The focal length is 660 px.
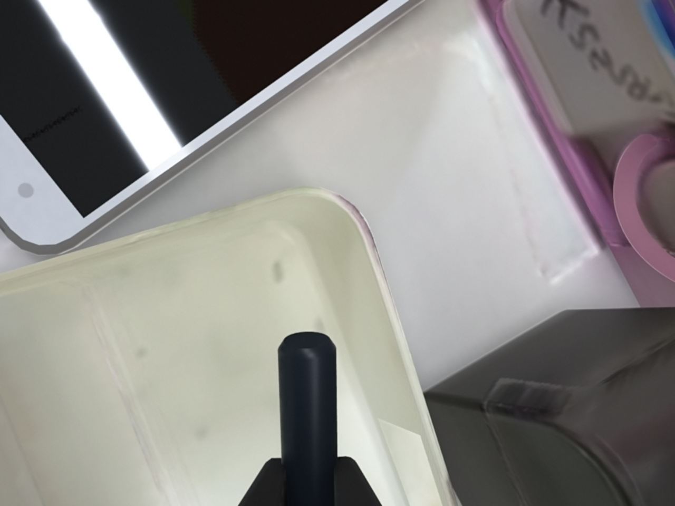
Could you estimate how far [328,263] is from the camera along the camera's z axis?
138 mm

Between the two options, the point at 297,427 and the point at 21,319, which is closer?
the point at 297,427

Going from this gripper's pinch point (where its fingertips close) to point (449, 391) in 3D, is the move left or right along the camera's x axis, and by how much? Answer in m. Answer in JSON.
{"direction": "right", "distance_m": 0.029}

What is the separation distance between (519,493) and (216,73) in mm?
108

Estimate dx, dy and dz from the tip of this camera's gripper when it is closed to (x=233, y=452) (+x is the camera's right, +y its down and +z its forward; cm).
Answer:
(-1.9, 0.7, 4.3)

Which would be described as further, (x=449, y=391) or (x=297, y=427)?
(x=449, y=391)

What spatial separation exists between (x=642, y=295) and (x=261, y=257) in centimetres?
9.9

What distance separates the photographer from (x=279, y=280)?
0.493 ft

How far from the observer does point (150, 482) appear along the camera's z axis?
14.7cm

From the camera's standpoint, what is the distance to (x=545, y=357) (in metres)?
0.137

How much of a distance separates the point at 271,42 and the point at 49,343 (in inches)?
3.14

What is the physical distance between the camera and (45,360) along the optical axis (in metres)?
0.141

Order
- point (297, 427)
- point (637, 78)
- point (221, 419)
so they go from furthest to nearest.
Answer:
point (221, 419), point (637, 78), point (297, 427)

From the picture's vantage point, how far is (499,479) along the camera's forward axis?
5.56 inches

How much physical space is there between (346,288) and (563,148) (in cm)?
7.1

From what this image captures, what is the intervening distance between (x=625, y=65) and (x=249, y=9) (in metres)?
0.077

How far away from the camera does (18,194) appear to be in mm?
133

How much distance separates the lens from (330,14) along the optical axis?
0.143m

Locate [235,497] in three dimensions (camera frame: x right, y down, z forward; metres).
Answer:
(-0.023, 0.056, 0.151)

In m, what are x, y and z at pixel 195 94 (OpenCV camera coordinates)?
(-0.030, -0.033, 0.138)

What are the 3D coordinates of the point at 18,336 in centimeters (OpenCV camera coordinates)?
(-6.7, 1.8, 14.0)

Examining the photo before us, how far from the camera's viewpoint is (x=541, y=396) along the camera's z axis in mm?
123

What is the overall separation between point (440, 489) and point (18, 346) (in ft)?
0.301

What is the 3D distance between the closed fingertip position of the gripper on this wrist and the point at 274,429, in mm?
46

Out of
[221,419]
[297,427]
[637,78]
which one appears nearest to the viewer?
[297,427]
